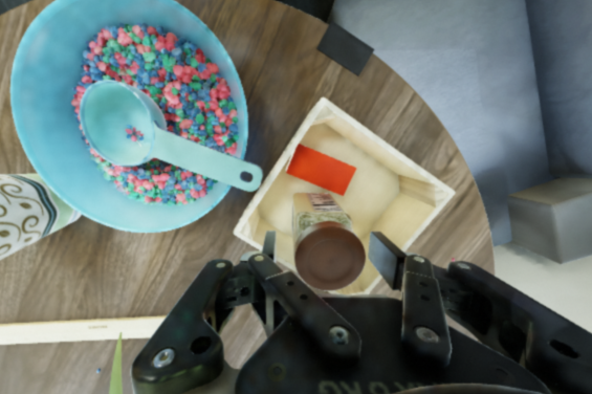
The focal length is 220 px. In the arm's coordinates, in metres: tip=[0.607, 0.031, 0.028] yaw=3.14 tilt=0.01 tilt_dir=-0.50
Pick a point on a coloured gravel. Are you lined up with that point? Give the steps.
Coloured gravel: at (165, 87)
Going straight down, the gripper lands at: (309, 210)
Gap right in the image ≈ -0.126 m
Gap up in the image ≈ 0.115 m
Image right, in the arm's axes = (cos(yaw), sin(yaw)) = (cos(3.14), sin(3.14)) = (-1.000, 0.002)
Image up, in the arm's axes = (-sin(yaw), cos(yaw)) = (-0.002, -1.000)
Move = gap right × image right + gap up × image up = -0.126 × (-1.000, 0.002) + 0.115 × (-0.002, -1.000) = (0.126, -0.115) m
Goal = tip + move = (0.607, 0.031) + (0.126, -0.115) = (0.733, -0.084) m
Length of the move = √(0.126² + (-0.115)²) = 0.171 m
Lined up (within 0.02 m)? 0.171 ≥ 0.02, so no
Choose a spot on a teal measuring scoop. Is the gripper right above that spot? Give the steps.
Teal measuring scoop: at (143, 134)
Going straight down, the gripper lands at: (309, 210)
Gap right in the image ≈ -0.151 m
Gap up in the image ≈ 0.078 m
Image right, in the arm's axes = (cos(yaw), sin(yaw)) = (cos(3.14), sin(3.14)) = (-1.000, 0.002)
Image up, in the arm's axes = (-sin(yaw), cos(yaw)) = (-0.002, -1.000)
Move = gap right × image right + gap up × image up = -0.151 × (-1.000, 0.002) + 0.078 × (-0.002, -1.000) = (0.151, -0.078) m
Goal = tip + move = (0.607, 0.031) + (0.151, -0.078) = (0.758, -0.047) m
Length of the move = √(0.151² + (-0.078)²) = 0.170 m
Lined up (within 0.02 m)? 0.170 ≥ 0.02, so no
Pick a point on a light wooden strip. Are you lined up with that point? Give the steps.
Light wooden strip: at (88, 328)
Going straight down, the gripper lands at: (309, 210)
Gap right in the image ≈ -0.273 m
Gap up in the image ≈ -0.159 m
Image right, in the arm's axes = (cos(yaw), sin(yaw)) = (cos(3.14), sin(3.14)) = (-1.000, 0.002)
Image up, in the arm's axes = (-sin(yaw), cos(yaw)) = (-0.002, -1.000)
Move = gap right × image right + gap up × image up = -0.273 × (-1.000, 0.002) + (-0.159) × (-0.002, -1.000) = (0.273, 0.158) m
Goal = tip + move = (0.607, 0.031) + (0.273, 0.158) = (0.880, 0.189) m
Length of the move = √(0.273² + 0.158²) = 0.315 m
Lined up (within 0.02 m)? 0.315 ≥ 0.02, so no
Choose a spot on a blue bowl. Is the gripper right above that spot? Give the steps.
Blue bowl: at (50, 69)
Going straight down, the gripper lands at: (309, 210)
Gap right in the image ≈ -0.209 m
Gap up in the image ≈ 0.125 m
Image right, in the arm's axes = (cos(yaw), sin(yaw)) = (cos(3.14), sin(3.14)) = (-1.000, 0.002)
Image up, in the arm's axes = (-sin(yaw), cos(yaw)) = (-0.002, -1.000)
Move = gap right × image right + gap up × image up = -0.209 × (-1.000, 0.002) + 0.125 × (-0.002, -1.000) = (0.209, -0.125) m
Goal = tip + move = (0.607, 0.031) + (0.209, -0.125) = (0.816, -0.094) m
Length of the move = √(0.209² + (-0.125)²) = 0.244 m
Lined up (within 0.02 m)? 0.244 ≥ 0.02, so no
